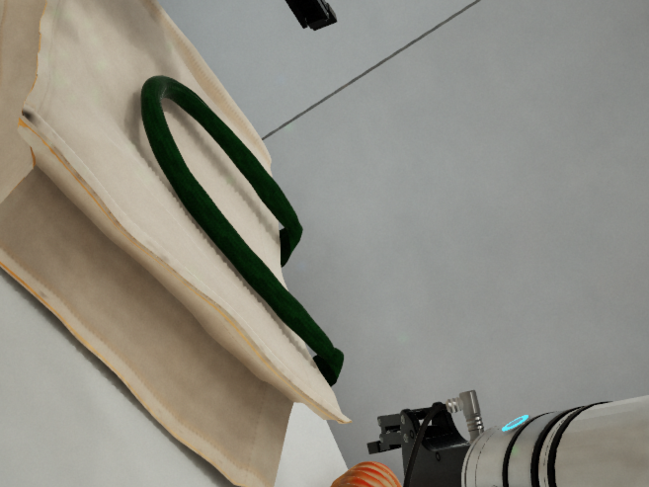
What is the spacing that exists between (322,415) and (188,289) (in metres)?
0.11

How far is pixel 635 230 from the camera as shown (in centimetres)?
79.6

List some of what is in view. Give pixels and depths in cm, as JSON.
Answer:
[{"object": "cream handbag", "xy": [312, 336], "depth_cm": 59.7}]

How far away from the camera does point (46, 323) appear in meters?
0.47

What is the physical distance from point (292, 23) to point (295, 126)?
0.363ft

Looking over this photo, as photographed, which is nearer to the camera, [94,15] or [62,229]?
[62,229]

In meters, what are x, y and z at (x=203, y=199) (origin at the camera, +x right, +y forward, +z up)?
(-0.066, 0.587, 0.024)

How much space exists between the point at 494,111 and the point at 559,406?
251 mm

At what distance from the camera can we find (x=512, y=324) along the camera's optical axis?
80.6 centimetres

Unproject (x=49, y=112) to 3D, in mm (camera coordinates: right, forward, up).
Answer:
(-118, 462, 57)

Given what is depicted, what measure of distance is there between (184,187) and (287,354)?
0.354ft

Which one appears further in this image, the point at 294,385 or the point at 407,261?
the point at 407,261

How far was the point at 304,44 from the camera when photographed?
3.221 ft

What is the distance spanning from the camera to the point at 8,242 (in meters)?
0.46

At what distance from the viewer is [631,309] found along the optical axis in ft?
2.54

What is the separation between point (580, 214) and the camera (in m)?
0.82

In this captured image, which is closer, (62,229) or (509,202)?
(62,229)

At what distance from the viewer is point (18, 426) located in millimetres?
399
